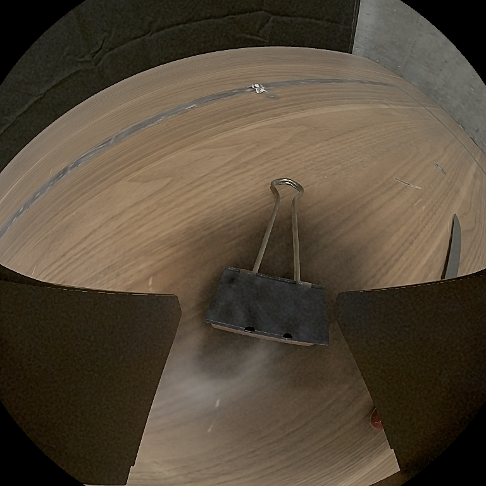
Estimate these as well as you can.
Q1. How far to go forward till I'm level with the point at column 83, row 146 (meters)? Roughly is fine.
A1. 0.14 meters or so.

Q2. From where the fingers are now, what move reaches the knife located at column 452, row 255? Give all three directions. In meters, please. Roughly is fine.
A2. The knife located at column 452, row 255 is 0.17 meters to the right, 0.00 meters up and 0.02 meters forward.

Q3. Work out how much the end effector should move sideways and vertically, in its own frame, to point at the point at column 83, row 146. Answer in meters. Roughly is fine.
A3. In the tool frame, pointing the fingers straight at the point at column 83, row 146 calls for a shift of 0.20 meters to the left and 0.09 meters up.

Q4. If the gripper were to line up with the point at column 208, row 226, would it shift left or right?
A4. left

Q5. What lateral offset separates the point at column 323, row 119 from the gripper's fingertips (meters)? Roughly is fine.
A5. 0.08 meters to the right or so.

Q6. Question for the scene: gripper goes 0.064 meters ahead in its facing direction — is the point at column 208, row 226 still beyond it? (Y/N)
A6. N.

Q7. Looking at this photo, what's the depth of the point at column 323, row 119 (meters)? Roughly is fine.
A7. About 0.17 meters from the camera.

